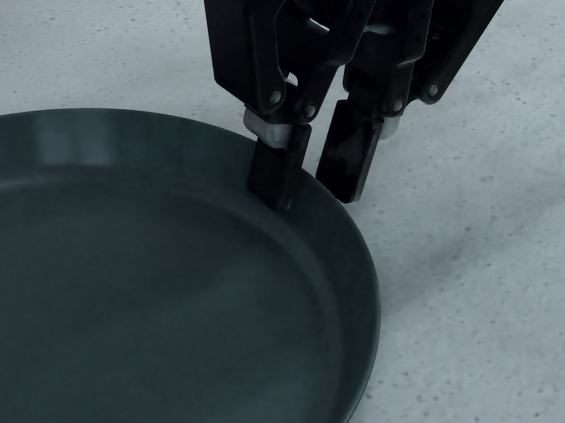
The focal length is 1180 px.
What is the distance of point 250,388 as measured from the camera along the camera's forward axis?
416 mm

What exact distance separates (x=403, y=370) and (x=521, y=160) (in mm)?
143

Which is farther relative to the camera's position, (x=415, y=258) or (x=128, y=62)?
(x=128, y=62)

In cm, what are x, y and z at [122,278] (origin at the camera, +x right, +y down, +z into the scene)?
(-6.3, 2.7, 46.4)

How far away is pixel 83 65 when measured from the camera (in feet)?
1.996

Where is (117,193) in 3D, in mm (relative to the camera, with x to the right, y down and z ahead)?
(-71, -8, 508)

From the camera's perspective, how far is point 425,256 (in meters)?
0.481

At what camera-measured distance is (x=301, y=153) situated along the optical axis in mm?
437

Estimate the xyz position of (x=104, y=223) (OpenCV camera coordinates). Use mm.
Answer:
(-74, 5, 492)

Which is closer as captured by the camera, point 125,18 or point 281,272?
point 281,272

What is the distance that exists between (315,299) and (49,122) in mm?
147

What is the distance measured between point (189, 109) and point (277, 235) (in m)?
0.120

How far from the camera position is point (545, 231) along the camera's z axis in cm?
49.0

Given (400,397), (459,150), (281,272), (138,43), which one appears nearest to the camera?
(400,397)

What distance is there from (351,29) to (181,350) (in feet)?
0.433

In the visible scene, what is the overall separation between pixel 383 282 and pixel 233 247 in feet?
0.203

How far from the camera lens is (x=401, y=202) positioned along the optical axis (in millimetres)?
509

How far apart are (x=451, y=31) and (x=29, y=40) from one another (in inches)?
10.42

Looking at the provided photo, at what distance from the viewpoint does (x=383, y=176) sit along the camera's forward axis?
524 mm

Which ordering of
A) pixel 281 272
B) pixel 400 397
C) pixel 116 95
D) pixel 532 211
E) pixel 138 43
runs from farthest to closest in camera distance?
pixel 138 43, pixel 116 95, pixel 532 211, pixel 281 272, pixel 400 397

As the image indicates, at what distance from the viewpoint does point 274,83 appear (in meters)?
0.407

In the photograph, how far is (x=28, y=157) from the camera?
51.2cm

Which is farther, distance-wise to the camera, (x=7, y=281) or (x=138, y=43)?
(x=138, y=43)
